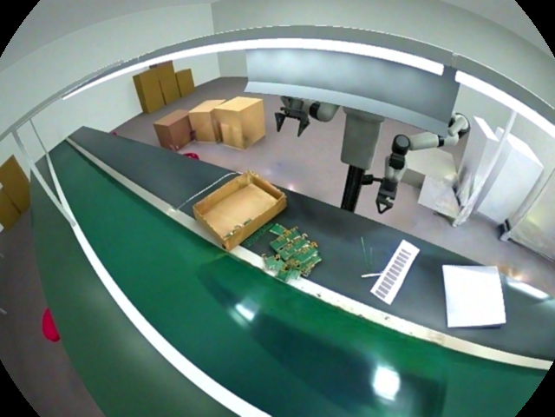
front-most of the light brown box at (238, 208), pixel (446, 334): pixel (446, 334)
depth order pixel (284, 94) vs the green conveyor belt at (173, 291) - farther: the green conveyor belt at (173, 291)
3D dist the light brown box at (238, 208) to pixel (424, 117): 86.1cm
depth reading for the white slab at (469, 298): 60.4cm
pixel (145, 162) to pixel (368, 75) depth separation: 98.1cm
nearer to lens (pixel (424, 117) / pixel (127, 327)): pixel (424, 117)
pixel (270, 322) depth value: 67.9cm
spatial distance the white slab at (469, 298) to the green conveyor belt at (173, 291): 123.1cm
